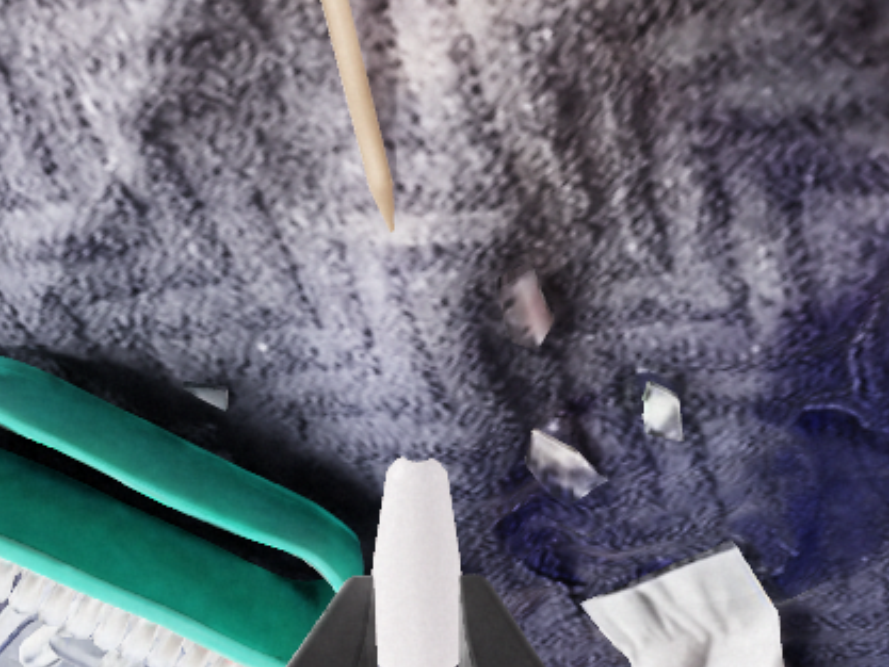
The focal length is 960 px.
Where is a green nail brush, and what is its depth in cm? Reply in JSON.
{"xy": [7, 393], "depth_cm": 16.9}
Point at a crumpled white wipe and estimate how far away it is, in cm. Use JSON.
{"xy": [674, 651], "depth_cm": 20.8}
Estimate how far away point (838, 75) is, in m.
0.138
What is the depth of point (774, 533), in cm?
18.7
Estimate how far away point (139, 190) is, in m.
0.156
